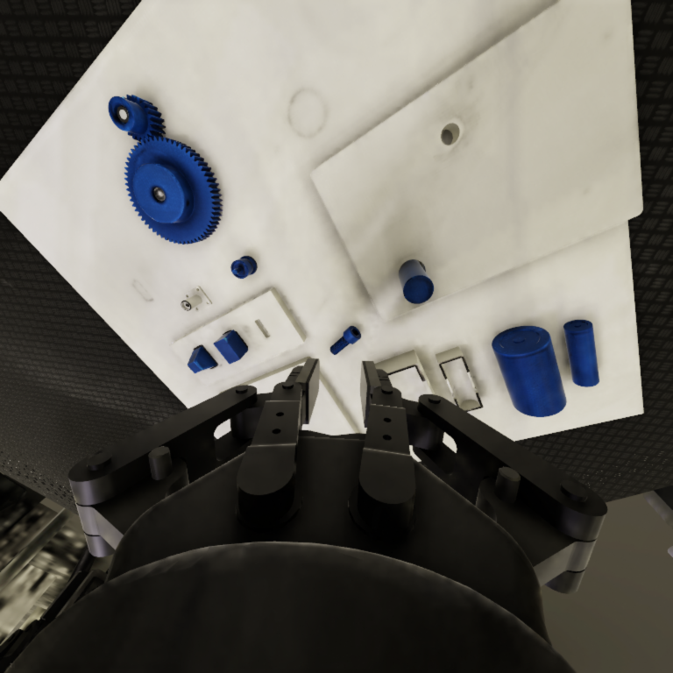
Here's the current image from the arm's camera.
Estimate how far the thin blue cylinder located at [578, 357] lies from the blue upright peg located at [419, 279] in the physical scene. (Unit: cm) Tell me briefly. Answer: 14.0 centimeters
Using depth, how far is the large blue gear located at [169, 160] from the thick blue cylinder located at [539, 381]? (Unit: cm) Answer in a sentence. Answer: I'd say 27.6 centimeters.
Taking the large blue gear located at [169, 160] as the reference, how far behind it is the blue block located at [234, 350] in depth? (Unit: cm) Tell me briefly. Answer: About 4.5 centimeters further away.
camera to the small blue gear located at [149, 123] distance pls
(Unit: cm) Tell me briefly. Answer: Approximately 15.4 centimeters.
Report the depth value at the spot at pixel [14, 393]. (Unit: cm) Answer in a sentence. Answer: It's about 32.2 centimeters away.
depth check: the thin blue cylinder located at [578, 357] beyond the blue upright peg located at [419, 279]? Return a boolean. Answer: True
